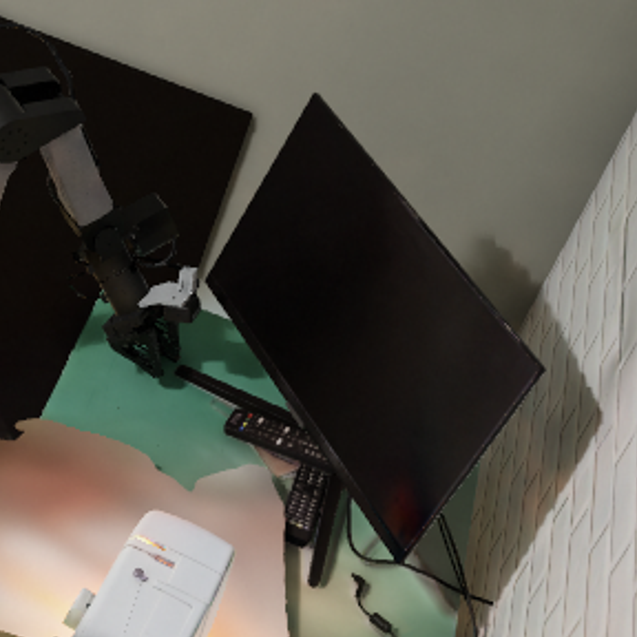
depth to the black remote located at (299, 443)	2.27 metres.
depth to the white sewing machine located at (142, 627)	1.61 metres.
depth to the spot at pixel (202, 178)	2.71 metres.
